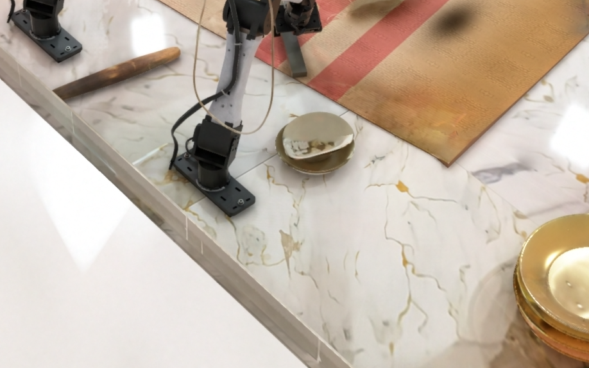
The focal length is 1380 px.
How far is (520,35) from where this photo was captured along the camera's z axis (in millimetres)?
3251

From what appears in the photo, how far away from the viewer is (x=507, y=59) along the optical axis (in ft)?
10.468

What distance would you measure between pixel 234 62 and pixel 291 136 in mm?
269

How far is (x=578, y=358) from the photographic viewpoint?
257.8 centimetres

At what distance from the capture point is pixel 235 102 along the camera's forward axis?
9.086ft

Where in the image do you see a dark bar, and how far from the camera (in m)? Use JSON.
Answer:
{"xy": [292, 62], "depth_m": 3.138}

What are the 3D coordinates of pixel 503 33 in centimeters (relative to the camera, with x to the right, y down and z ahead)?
(49.3, -35.4, 325.4)

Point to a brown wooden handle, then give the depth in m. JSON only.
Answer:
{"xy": [110, 75], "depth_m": 3.075}

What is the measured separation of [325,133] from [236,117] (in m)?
0.244

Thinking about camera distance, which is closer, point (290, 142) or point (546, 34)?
point (290, 142)

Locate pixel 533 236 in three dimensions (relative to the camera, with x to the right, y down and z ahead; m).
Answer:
(0.467, 0.102, 2.706)

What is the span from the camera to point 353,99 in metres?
3.082

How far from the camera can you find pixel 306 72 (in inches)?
122.82

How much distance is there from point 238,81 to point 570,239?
0.728 metres

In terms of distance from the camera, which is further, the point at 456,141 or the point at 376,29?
the point at 376,29

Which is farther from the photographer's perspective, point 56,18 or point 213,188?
point 56,18

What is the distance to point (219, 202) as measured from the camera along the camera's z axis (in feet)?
9.300

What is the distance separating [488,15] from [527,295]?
0.910 meters

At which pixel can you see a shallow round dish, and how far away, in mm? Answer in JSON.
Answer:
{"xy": [335, 135], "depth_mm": 2941}

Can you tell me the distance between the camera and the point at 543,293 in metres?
2.633
